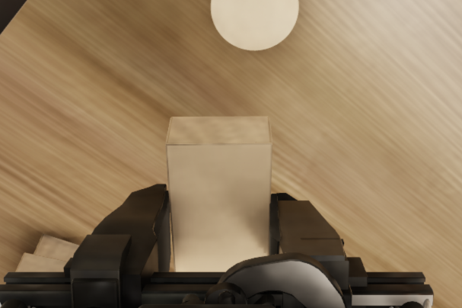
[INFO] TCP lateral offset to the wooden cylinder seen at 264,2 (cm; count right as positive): 1.3
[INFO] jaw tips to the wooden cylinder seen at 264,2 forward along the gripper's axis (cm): 1.8
